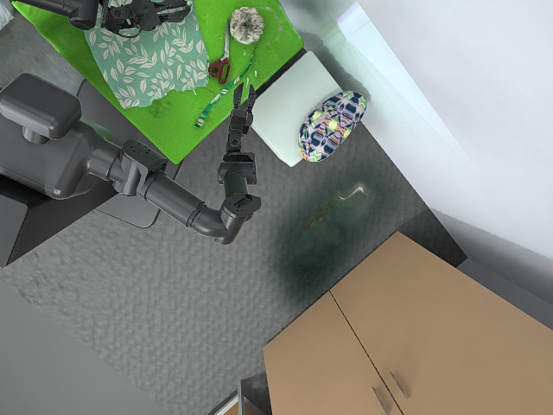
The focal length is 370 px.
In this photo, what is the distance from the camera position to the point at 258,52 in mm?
1428

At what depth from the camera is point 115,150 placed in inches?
39.36

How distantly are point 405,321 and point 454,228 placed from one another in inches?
34.34

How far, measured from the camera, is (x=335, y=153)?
2.32 meters

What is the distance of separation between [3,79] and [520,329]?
2691mm

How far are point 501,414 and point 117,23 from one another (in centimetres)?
173.7

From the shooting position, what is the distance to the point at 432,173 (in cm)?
193.7

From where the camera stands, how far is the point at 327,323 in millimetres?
2206

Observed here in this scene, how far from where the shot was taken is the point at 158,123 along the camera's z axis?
1440 millimetres

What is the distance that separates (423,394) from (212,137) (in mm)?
1666

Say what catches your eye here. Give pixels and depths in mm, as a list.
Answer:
- cream floral pincushion (251, 20): 1351 mm
- red-handled scissors (226, 51): 1406 mm
- green leaf-print fabric strip (201, 119): 1455 mm

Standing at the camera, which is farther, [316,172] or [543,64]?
[316,172]

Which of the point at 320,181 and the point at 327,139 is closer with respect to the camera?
the point at 327,139

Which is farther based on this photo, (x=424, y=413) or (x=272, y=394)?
(x=272, y=394)

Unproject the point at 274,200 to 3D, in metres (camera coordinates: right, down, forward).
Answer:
(-0.014, -0.046, 2.336)

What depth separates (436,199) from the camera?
2.20 metres

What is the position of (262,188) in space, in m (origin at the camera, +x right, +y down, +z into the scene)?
(-0.089, -0.115, 2.310)

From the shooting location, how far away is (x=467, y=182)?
5.428 ft
